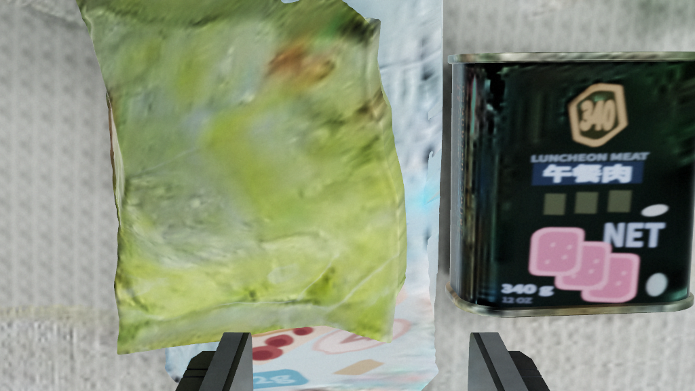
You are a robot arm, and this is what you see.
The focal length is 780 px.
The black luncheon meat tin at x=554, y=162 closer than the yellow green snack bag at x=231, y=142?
No.
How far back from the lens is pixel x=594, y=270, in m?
0.276 m.
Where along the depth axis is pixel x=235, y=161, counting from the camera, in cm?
22.5 cm.
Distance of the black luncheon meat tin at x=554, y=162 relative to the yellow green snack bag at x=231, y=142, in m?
0.114 m.
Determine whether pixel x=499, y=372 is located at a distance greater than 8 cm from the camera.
Yes.
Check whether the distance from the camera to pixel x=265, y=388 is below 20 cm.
No.
